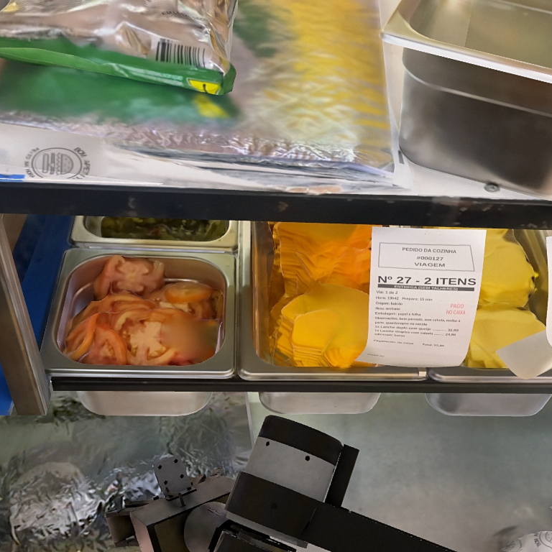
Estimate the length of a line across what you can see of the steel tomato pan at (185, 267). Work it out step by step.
Real size ≈ 18.3 cm
Edges: (49, 311), (236, 314)
Size in pixels = √((236 - 49)² + (314 - 311)²) = 187 px
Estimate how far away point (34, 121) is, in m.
0.542
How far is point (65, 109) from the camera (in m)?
0.556
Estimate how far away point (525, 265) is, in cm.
89.9
